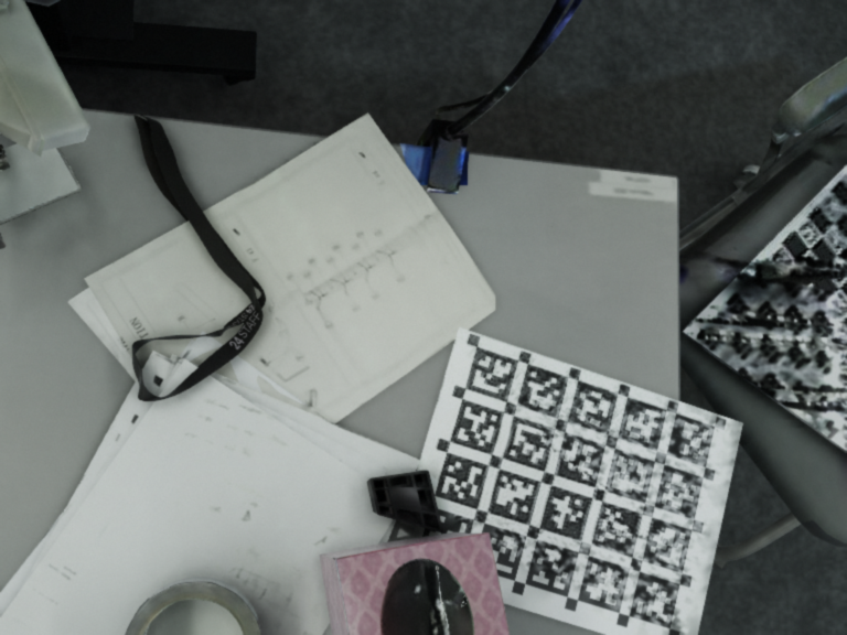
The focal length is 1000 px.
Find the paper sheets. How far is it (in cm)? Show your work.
Location: (363, 222)
Edge pixels: (265, 175), (402, 376)
Size in the image = √((402 - 265)² + (376 - 175)²) = 243 px
Real size ≈ 21.1 cm
Distance from the camera = focal length · real size / size in the image = 1000 · 21.1 / 243 = 86.8 cm
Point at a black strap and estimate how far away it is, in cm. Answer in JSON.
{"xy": [165, 175], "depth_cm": 84.3}
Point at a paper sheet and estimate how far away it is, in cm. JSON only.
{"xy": [135, 412], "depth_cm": 80.4}
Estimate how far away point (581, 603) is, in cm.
85.2
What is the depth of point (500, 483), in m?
0.858
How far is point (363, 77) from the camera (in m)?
1.706
